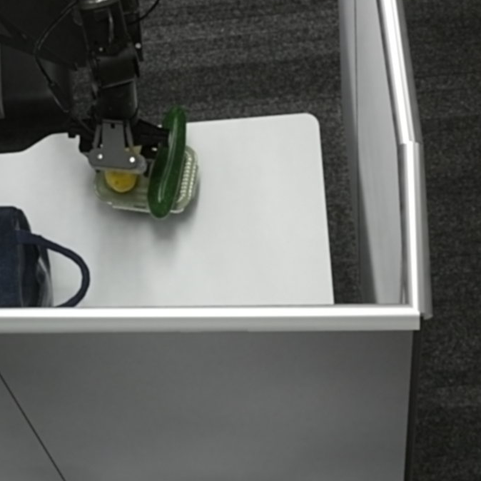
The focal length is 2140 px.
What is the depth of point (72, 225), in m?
3.160
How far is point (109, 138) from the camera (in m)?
2.943
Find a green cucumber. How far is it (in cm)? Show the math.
Pixel: (158, 199)
Edge pixels: (156, 219), (179, 106)
Size in pixels = sqrt((179 - 156)**2 + (219 - 106)**2) = 115 px
Physical size ~ 17.3 cm
Distance = focal length * physical size / size in pixels = 2140 * 17.3 / 115 = 321.9 cm
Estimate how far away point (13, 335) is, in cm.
195.2
